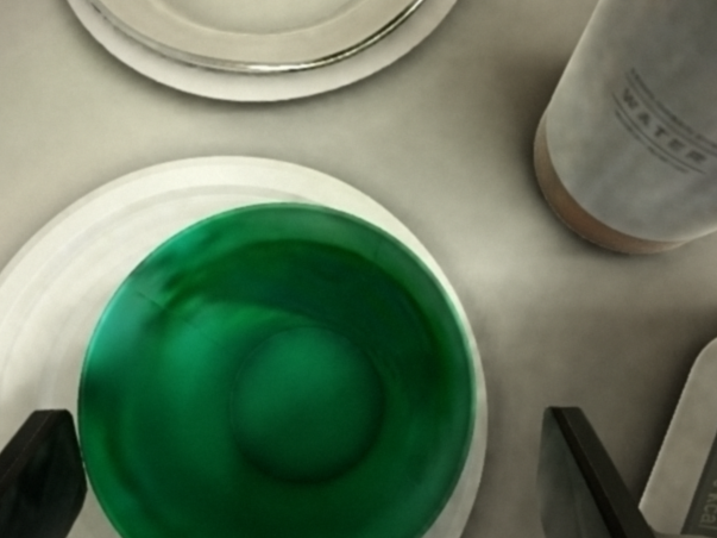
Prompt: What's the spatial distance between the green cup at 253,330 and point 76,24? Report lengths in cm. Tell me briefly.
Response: Roughly 16.3 centimeters.

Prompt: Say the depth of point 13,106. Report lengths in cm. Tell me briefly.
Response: Point 13,106 sits about 24.6 centimeters away.

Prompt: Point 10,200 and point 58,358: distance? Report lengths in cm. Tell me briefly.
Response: It's about 6.7 centimeters.

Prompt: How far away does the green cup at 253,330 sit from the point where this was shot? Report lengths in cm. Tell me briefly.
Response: 19.1 centimeters from the camera.

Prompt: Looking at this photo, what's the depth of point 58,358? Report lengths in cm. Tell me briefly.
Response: I'd say 21.9 centimeters.

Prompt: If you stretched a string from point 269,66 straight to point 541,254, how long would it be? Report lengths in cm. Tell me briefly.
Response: Looks like 12.4 centimeters.

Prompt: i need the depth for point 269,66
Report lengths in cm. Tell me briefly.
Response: 22.7 centimeters.

